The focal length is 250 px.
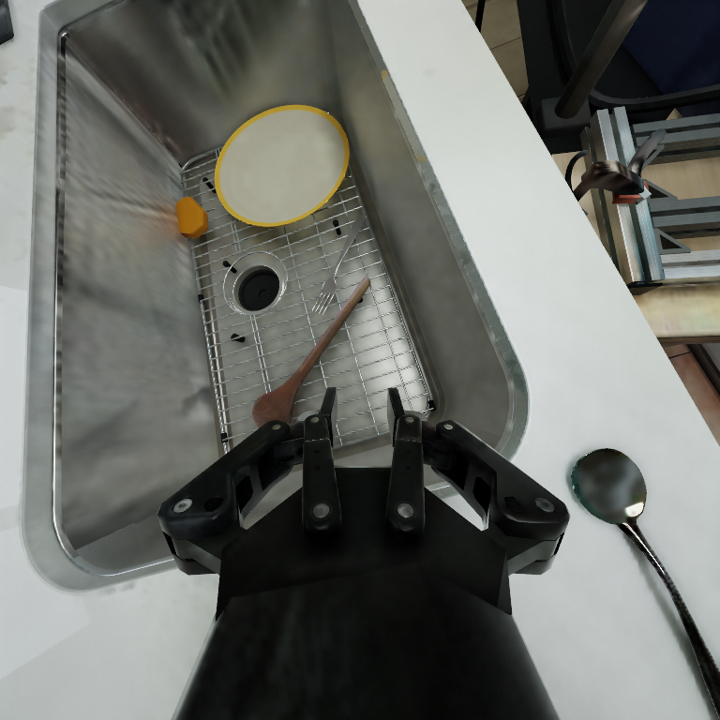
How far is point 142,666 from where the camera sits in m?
0.18

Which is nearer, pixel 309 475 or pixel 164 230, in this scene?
pixel 309 475

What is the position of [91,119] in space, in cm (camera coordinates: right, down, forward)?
(-39.8, -35.6, 37.5)

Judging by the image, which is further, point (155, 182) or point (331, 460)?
point (155, 182)

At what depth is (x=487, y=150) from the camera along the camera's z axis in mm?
210

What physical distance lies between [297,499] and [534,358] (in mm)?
175

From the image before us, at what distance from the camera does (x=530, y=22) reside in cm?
45.9

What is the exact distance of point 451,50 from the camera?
0.770 ft

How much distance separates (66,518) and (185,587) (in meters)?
0.16

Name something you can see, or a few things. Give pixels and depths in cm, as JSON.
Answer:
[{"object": "shiny metal utensil", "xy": [618, 479], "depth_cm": 15.4}, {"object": "yellow-rimmed plate", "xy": [296, 142], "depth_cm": 50.8}, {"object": "fork", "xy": [354, 230], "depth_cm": 45.0}, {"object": "orange block", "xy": [188, 209], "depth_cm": 49.9}, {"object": "sink rack", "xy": [225, 439], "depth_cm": 42.2}, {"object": "brown wooden cooking spoon", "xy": [281, 396], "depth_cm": 41.5}]

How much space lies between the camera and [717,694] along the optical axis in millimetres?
128

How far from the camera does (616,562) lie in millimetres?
149

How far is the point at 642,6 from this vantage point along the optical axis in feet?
0.95

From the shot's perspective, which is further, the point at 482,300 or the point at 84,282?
the point at 84,282

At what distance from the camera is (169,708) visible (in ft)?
0.55

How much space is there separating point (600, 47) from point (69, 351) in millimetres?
738

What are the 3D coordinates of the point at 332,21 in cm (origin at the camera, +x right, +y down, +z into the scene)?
(-4.3, -52.3, 39.0)

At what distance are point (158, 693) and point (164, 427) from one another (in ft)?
0.87
